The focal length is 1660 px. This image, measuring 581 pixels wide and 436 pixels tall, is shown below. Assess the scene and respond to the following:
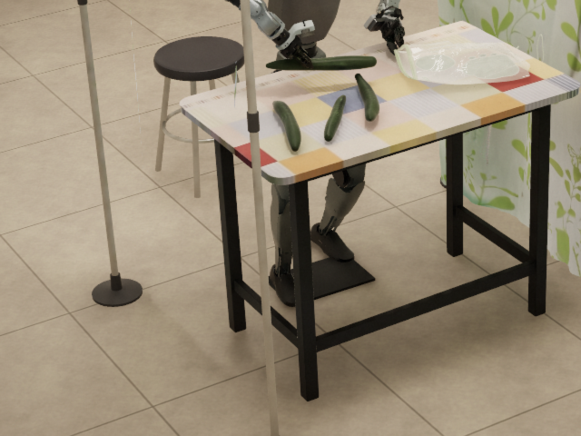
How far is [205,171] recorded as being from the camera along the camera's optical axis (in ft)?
19.532

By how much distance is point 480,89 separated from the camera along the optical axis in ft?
15.288

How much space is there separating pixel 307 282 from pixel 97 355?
0.796 metres

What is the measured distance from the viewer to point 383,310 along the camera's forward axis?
5.070m

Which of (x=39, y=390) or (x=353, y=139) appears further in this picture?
(x=39, y=390)

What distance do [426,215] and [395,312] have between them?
92.7 centimetres

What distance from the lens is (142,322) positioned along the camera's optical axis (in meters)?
5.082

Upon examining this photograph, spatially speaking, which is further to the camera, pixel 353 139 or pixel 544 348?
pixel 544 348

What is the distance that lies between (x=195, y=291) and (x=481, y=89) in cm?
116.8

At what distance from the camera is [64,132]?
6.302 metres

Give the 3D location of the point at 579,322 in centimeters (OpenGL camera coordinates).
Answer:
(86.1, -31.0, -495.4)

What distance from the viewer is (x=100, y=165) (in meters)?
5.011

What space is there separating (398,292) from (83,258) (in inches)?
41.74

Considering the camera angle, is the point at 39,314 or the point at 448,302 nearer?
the point at 448,302

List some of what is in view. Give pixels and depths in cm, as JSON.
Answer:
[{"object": "clear zipper bag", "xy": [484, 60], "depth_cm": 469.2}, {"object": "green cucumber", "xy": [345, 64], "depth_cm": 465.7}]

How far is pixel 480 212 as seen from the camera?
5.581 m

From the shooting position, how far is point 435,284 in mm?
5185

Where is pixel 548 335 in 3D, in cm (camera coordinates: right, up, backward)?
(76.1, -34.6, -489.8)
